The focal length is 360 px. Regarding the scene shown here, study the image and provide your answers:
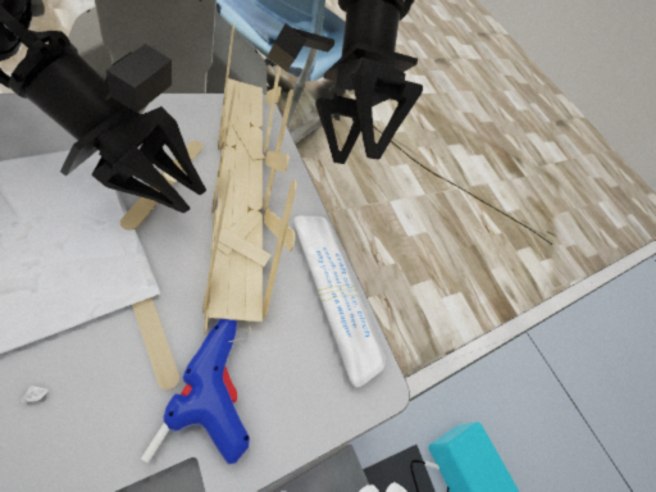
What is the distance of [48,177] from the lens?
0.40 meters

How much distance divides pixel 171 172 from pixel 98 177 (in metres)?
0.07

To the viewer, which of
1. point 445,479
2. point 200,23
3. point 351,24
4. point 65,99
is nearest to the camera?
point 65,99

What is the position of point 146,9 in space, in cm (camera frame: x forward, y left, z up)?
(59.6, 29.9, 38.9)

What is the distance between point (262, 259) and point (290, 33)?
9.09 inches

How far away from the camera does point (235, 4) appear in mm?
1170

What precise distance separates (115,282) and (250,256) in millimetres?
135

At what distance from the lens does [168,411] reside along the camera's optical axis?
0.31 m

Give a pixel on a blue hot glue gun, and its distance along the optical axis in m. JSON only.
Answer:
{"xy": [205, 402], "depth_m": 0.321}

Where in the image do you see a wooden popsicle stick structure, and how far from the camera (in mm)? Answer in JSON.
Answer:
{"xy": [241, 147], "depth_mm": 495}

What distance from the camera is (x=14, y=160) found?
39.4 centimetres

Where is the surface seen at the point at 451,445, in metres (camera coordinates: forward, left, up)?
(0.500, -0.171, -0.276)

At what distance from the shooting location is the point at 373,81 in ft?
1.08

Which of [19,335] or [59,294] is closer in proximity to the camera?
[19,335]

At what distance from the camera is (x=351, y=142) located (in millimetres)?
449

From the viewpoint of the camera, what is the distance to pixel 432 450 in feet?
1.75

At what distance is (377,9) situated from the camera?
0.36m

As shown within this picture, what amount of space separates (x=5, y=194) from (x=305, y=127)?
1.16m

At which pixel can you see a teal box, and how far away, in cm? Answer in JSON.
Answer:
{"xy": [463, 469], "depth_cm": 48.9}

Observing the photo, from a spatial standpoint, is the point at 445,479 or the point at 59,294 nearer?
the point at 59,294
